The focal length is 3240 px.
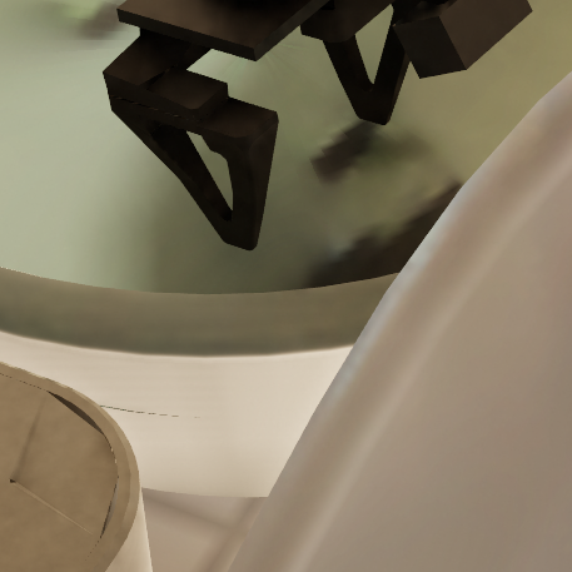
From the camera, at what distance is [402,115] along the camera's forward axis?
1304mm

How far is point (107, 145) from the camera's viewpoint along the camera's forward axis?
4.271 feet

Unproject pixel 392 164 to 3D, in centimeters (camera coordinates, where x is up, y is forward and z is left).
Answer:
(4.8, 128.6, -4.2)

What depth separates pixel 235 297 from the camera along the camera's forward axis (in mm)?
1120

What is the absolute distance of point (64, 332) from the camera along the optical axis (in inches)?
43.95

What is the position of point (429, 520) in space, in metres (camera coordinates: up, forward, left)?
(-0.039, 0.542, -0.024)

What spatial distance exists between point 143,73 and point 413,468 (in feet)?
2.173

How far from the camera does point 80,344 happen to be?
1119mm

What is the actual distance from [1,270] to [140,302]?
52mm

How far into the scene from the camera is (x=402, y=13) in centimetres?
125.0

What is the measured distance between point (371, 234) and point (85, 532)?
0.322m

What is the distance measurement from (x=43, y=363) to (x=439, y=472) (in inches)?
26.03

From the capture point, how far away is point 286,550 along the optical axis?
21.72 inches

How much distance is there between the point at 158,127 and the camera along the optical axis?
1209 mm

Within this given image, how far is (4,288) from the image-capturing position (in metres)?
1.129

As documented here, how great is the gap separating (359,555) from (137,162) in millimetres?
758

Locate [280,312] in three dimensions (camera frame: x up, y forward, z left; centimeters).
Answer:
(-0.9, 111.4, 0.2)
